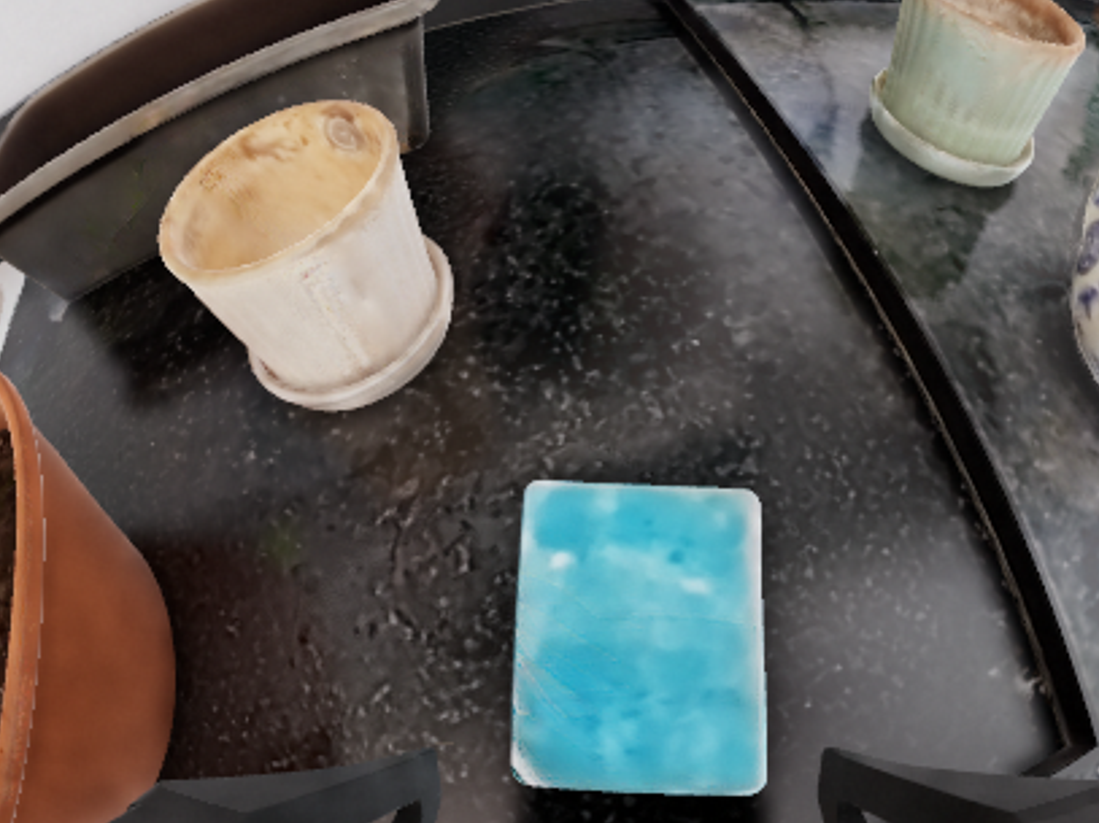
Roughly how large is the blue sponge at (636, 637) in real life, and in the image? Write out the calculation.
Actual size ≈ 8.0 cm
Endpoints: (513, 634), (763, 641)
Size in pixels = sqrt((763 - 513)^2 + (641 - 634)^2) = 250 px
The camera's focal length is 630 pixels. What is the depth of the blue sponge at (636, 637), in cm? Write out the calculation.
Depth = focal length * actual size / size in pixels = 630 * 8.0 / 250 = 20.2 cm
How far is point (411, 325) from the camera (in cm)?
24.6
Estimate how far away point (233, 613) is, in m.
0.216
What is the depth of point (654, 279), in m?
0.284
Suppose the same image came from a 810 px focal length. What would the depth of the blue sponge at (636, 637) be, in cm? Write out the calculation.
Depth = focal length * actual size / size in pixels = 810 * 8.0 / 250 = 25.9 cm
